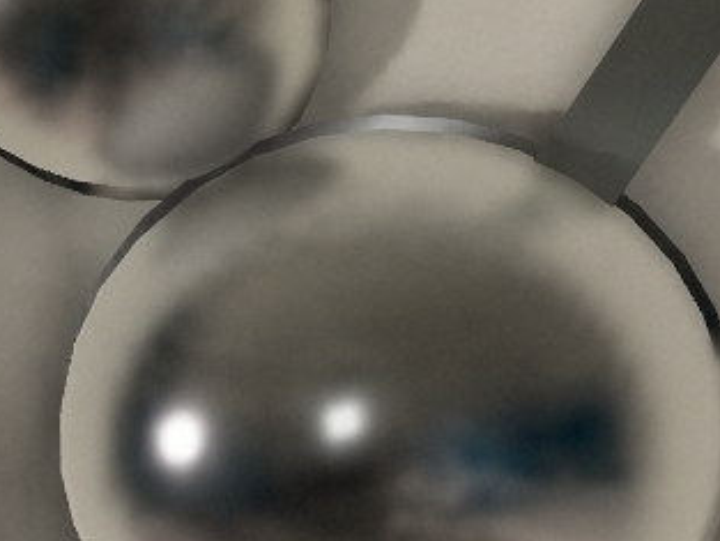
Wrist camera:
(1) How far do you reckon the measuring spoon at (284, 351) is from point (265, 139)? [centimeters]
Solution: 1.6 cm
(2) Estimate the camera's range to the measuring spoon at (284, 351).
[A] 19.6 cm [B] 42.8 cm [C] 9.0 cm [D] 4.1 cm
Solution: [C]
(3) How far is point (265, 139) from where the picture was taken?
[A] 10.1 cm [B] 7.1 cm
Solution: [A]
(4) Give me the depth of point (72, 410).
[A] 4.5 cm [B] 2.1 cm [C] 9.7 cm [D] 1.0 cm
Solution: [C]
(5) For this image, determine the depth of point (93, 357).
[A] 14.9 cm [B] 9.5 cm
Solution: [B]
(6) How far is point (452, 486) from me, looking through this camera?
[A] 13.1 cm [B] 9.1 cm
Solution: [B]
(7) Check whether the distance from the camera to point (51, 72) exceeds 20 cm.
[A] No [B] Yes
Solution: [A]
